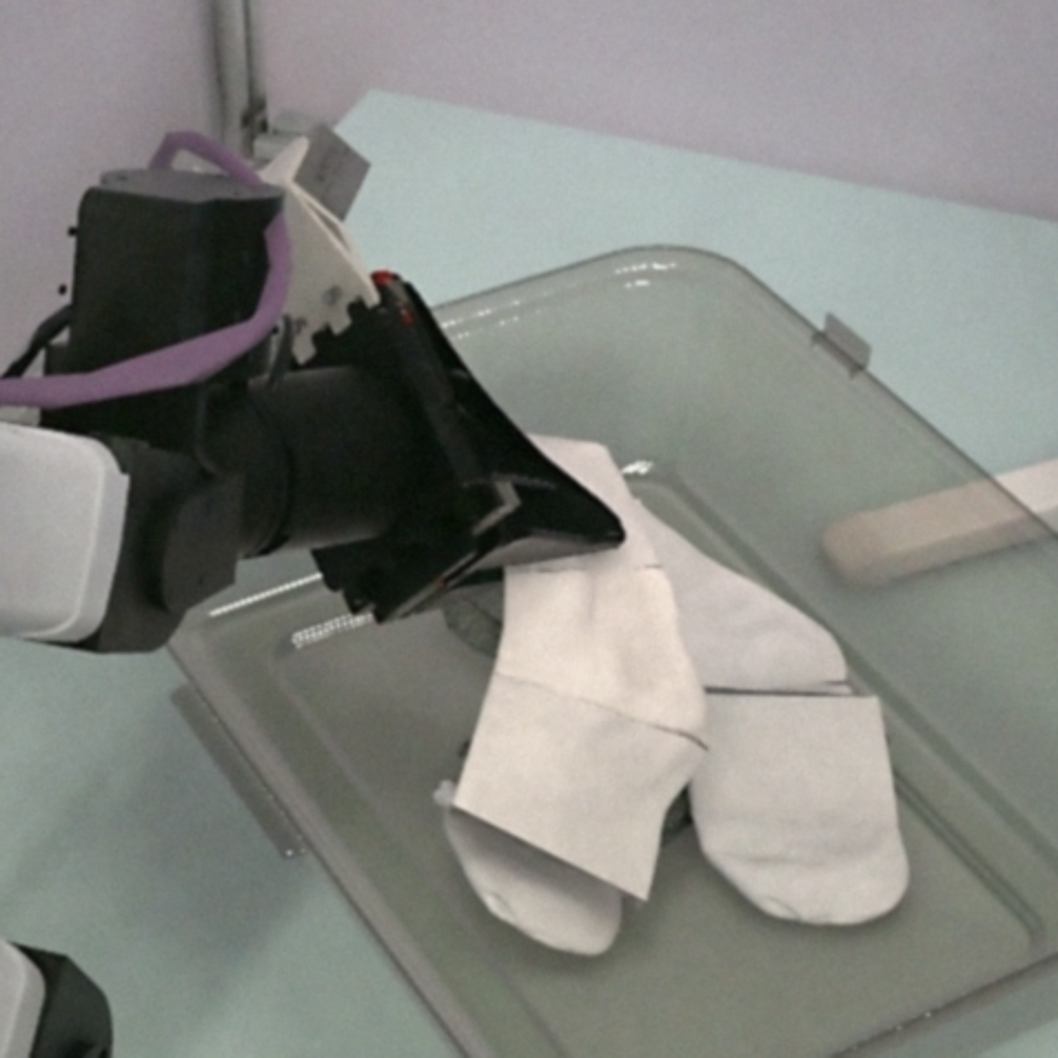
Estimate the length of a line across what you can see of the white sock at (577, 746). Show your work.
Physical size ≈ 15.1 cm
Edges: (527, 935), (639, 514)
Apparent size = sqrt((639 - 527)^2 + (935 - 514)^2) = 436 px
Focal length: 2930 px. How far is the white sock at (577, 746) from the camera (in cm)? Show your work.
Depth = focal length * physical size / apparent size = 2930 * 15.1 / 436 = 101.5 cm
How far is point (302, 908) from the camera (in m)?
1.05
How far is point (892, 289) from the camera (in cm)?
138.9
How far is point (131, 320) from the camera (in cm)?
85.3
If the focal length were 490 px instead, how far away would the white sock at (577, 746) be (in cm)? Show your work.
Depth = focal length * physical size / apparent size = 490 * 15.1 / 436 = 17.0 cm
